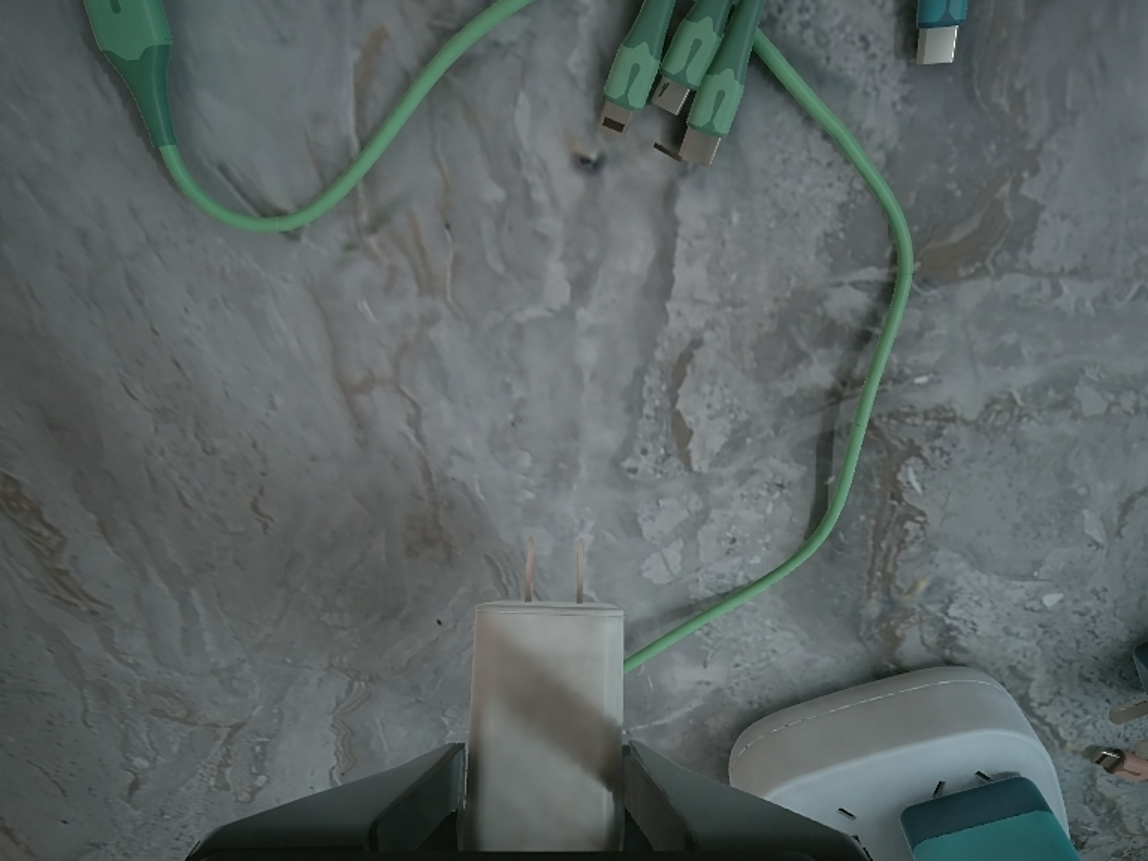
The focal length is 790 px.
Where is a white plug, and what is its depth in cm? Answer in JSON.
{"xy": [529, 749], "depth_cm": 15.2}
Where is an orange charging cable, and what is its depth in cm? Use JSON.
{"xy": [1129, 767], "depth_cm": 27.0}
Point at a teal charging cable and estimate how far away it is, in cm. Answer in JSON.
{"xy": [940, 35], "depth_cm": 16.9}
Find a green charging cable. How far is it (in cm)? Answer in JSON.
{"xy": [688, 66], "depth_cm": 16.9}
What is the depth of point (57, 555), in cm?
23.6
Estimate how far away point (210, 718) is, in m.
0.27
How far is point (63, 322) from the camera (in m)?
0.20
